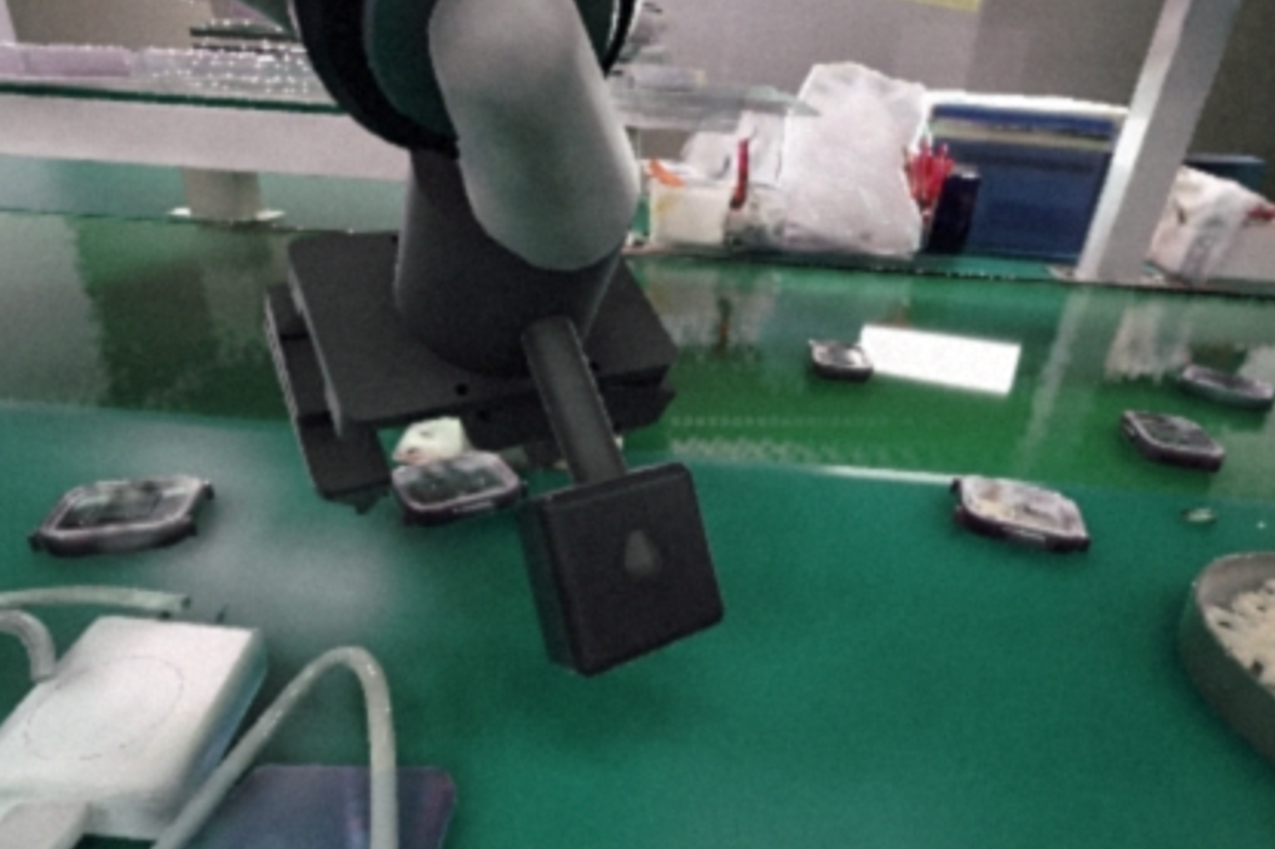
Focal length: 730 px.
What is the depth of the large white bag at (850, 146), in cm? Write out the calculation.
Physical size ≈ 18.7 cm
Edges: (847, 247), (853, 64)
Apparent size = sqrt((853 - 847)^2 + (247 - 64)^2) = 183 px
Distance from the camera = focal length * physical size / apparent size = 730 * 18.7 / 183 = 74.6 cm
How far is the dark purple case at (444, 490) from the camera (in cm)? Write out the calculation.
Physical size ≈ 4.8 cm
Edges: (395, 503), (514, 474)
Apparent size = sqrt((514 - 395)^2 + (503 - 474)^2) = 122 px
Distance from the camera = focal length * physical size / apparent size = 730 * 4.8 / 122 = 28.7 cm
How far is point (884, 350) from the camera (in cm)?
49.8
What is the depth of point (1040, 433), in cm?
39.2
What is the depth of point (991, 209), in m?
0.783
